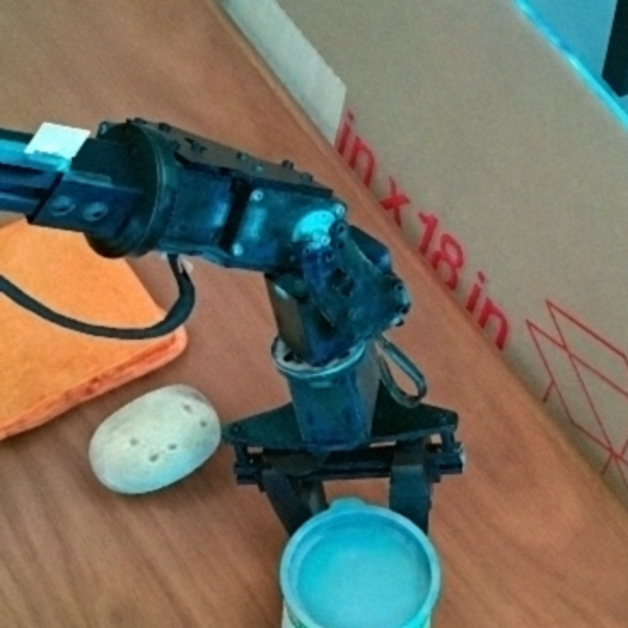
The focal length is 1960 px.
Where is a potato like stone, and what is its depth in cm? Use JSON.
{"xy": [156, 425], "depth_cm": 85.8}
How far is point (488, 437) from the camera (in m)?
0.910
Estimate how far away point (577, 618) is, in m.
0.858
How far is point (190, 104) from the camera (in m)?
1.018
